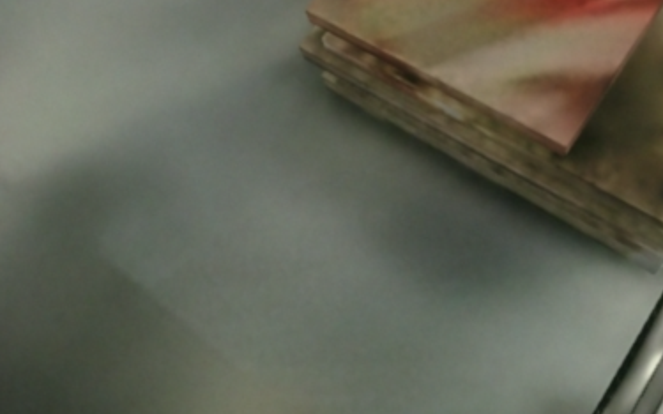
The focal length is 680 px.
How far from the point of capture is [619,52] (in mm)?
271

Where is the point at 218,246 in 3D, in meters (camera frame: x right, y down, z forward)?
(-0.056, 0.020, 0.349)

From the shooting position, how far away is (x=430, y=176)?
1.107 ft

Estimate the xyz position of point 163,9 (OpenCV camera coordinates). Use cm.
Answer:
(-9.9, -11.7, 41.4)

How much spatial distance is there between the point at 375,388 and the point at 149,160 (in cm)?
17.2

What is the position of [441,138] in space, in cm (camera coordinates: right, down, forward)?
(5.3, -3.3, 32.6)

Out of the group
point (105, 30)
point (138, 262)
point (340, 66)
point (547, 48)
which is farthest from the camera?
point (105, 30)

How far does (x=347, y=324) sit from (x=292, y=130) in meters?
0.109

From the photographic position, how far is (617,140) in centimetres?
26.7

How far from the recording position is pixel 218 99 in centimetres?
38.1

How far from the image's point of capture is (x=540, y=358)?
0.967 ft

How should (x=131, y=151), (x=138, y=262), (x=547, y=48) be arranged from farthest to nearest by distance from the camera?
(x=131, y=151) > (x=138, y=262) > (x=547, y=48)

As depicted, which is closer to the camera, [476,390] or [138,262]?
[476,390]

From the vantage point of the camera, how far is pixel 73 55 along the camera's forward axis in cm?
41.4

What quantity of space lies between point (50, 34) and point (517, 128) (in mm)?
295

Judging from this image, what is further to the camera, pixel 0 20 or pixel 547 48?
pixel 0 20

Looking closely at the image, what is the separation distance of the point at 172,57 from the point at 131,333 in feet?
0.515

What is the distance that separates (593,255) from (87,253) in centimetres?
25.1

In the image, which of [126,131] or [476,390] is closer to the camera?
[476,390]

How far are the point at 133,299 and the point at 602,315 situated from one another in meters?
0.223

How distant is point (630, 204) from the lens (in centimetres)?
25.8

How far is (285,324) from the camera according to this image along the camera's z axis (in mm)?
326

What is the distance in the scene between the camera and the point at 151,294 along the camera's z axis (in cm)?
34.7
